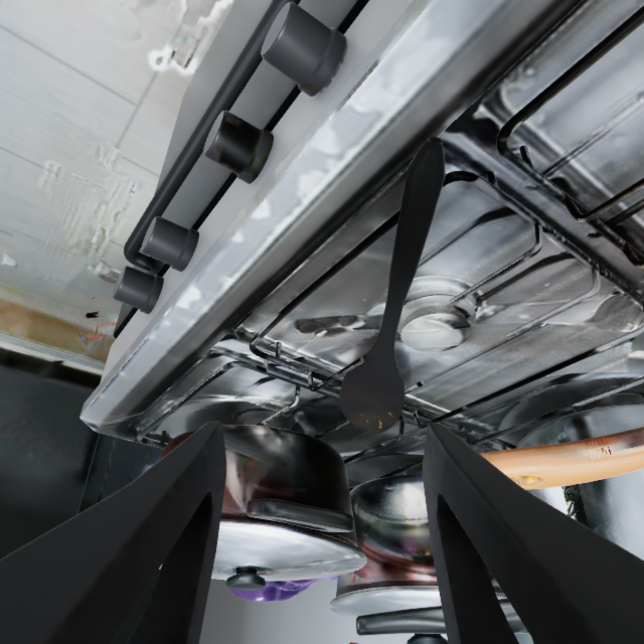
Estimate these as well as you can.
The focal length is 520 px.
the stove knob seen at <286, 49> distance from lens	30.0 centimeters.
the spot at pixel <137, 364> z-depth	47.5 centimeters.
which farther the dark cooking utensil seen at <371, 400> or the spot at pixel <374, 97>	The dark cooking utensil seen at <371, 400>.
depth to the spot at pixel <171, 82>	119.3 centimeters.
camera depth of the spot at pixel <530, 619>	6.1 centimeters.
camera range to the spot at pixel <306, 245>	32.9 centimeters.
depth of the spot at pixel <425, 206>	27.1 centimeters.
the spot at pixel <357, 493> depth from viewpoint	61.7 centimeters.
